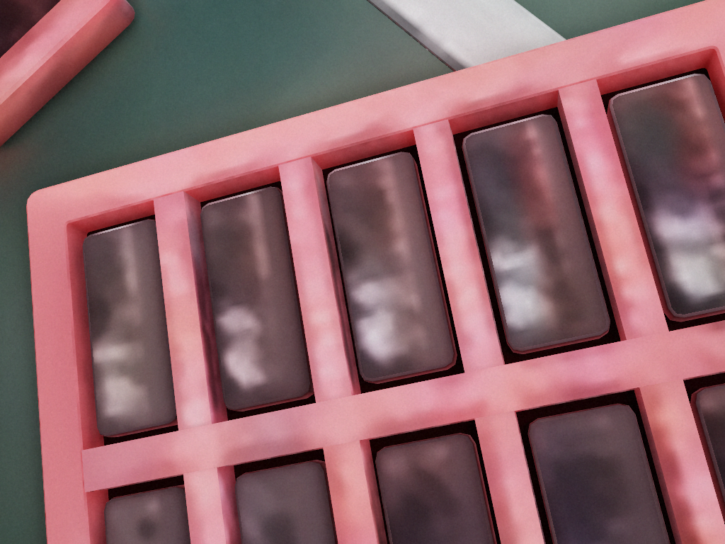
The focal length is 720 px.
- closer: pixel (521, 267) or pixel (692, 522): Pixel (692, 522).
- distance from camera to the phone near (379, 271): 14 in.
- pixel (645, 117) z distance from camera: 14 in.
